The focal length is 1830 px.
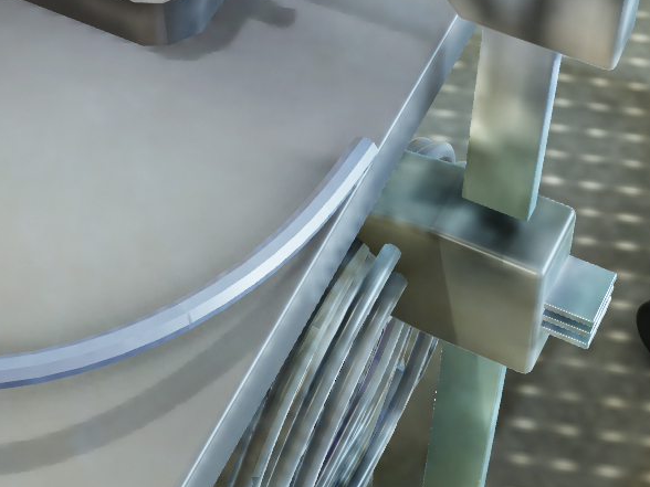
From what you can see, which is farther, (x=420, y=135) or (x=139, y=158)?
(x=420, y=135)

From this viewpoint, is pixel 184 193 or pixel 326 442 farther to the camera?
pixel 326 442

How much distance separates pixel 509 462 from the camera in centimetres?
106.3

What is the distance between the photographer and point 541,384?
1.09 m

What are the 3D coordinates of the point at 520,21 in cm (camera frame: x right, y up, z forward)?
(3.6, 4.1, 33.8)

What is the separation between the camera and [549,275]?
379mm

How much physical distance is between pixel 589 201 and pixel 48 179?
87.0cm

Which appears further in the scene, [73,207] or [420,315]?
[420,315]

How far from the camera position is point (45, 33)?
1.165ft

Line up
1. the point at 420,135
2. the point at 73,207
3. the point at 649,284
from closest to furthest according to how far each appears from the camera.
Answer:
the point at 73,207, the point at 649,284, the point at 420,135

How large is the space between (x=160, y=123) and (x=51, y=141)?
0.02 meters

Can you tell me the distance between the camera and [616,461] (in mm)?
1063

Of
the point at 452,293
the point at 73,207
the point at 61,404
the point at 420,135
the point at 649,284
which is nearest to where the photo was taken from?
the point at 61,404

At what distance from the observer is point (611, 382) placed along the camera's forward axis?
109.3 cm

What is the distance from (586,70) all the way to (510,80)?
91.4cm

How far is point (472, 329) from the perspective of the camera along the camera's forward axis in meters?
0.40

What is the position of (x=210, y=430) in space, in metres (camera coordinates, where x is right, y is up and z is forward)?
(-0.019, -0.031, 0.306)

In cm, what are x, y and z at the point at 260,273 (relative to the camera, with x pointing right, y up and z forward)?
(-1.1, -0.5, 31.2)

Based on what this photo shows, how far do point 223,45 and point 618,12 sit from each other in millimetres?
77

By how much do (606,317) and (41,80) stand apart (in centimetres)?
80.7

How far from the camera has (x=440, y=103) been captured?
1.23 meters

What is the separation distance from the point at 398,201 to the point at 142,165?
0.07 metres

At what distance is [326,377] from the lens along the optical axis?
0.38 metres
